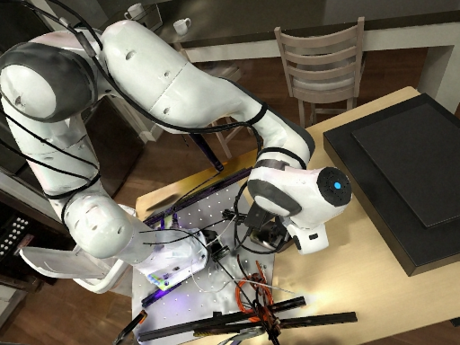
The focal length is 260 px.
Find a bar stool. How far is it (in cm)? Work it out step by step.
Location: (328, 68)
Edge pixels: (285, 78), (363, 69)
Size in the image = √((363 − 285)² + (78 − 69)²) = 79 px
Actual size ≈ 40.6 cm
Distance = focal length × actual size ÷ size in the image = 260 × 40.6 ÷ 79 = 133.6 cm
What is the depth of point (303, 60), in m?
1.21
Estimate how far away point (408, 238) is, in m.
0.64
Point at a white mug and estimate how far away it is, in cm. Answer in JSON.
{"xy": [182, 31], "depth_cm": 149.6}
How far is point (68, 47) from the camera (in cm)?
35.0
